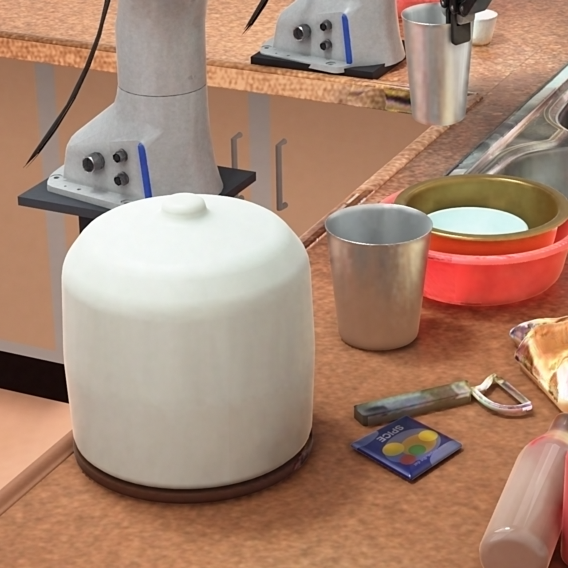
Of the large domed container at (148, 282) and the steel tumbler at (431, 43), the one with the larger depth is the steel tumbler.
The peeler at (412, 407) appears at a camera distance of 1.78 m.
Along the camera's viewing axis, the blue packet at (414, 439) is 1.73 m out.
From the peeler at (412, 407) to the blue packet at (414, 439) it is 0.06 m.
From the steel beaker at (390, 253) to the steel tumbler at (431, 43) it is 0.25 m.
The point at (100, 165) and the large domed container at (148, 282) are 0.72 m apart.
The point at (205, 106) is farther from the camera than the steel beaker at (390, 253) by 0.40 m.
